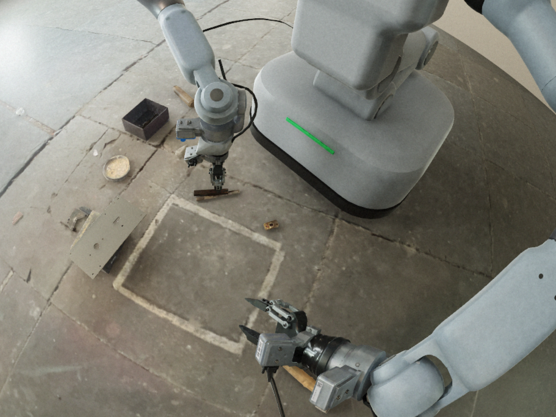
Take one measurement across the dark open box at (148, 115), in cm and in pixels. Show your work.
Real span ≈ 14.6 cm
Edge pixels: (130, 133), (161, 104)
Span in pixels = √((161 − 130)² + (133 − 104)²) = 42 px
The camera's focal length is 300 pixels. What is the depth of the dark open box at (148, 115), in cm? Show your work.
Distance from the camera = focal length × real span / span in pixels = 300 × 14.6 / 42 = 104.3 cm
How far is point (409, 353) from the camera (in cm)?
28.1
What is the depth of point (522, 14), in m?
0.236
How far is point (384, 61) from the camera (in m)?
0.488
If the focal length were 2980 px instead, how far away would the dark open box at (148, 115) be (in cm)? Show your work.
Distance from the camera = focal length × real span / span in pixels = 2980 × 14.6 / 42 = 1035.9 cm
